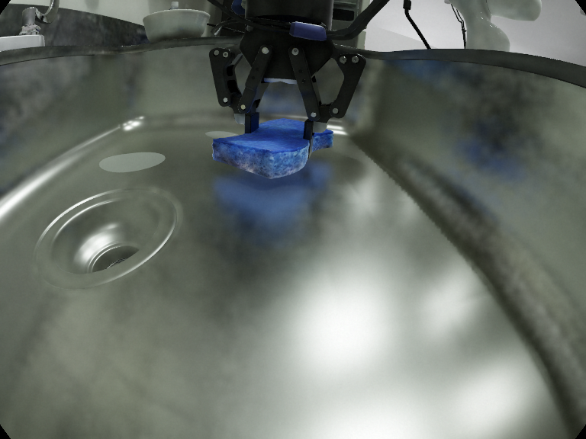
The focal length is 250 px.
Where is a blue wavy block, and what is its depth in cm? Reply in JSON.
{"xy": [287, 149], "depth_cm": 18.1}
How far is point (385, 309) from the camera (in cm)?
10.0
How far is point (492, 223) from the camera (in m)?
0.134
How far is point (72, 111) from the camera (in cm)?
18.5
